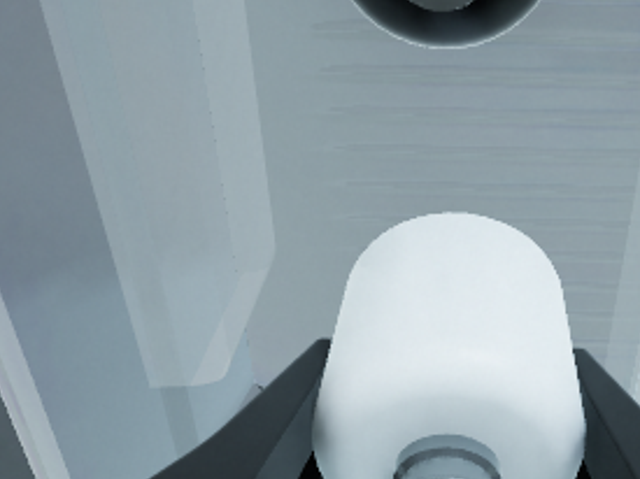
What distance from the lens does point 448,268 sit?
92 mm

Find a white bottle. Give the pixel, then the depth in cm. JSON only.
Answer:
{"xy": [408, 412], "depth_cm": 8.2}

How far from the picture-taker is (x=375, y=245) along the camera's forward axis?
107mm

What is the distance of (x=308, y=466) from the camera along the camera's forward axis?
0.333ft

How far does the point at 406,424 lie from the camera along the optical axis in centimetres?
8.3

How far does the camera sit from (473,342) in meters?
0.080

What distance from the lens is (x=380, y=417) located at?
0.272 ft

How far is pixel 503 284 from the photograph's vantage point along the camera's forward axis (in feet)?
0.294

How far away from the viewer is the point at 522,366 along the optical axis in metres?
0.079
